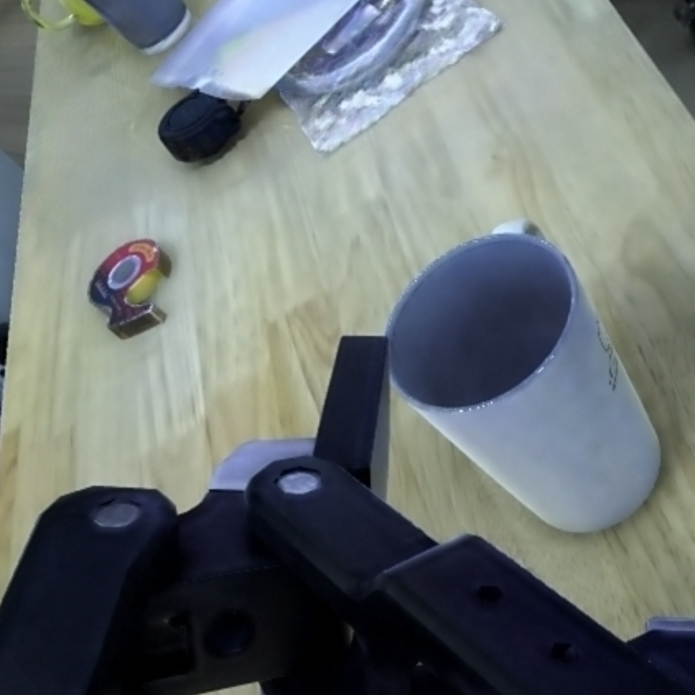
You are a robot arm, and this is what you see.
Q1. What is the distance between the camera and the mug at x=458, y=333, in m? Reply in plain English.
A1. Looking through the camera, the mug at x=458, y=333 is about 0.461 metres away.

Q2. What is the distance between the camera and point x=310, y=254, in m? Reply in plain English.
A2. Looking through the camera, point x=310, y=254 is about 0.696 metres away.

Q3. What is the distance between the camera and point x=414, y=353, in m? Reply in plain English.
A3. Looking through the camera, point x=414, y=353 is about 0.442 metres away.

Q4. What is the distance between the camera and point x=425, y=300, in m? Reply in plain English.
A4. Looking through the camera, point x=425, y=300 is about 0.445 metres away.

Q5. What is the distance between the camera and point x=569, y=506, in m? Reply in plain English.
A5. Looking through the camera, point x=569, y=506 is about 0.453 metres away.

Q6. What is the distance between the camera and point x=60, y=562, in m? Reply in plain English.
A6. Looking through the camera, point x=60, y=562 is about 0.104 metres away.

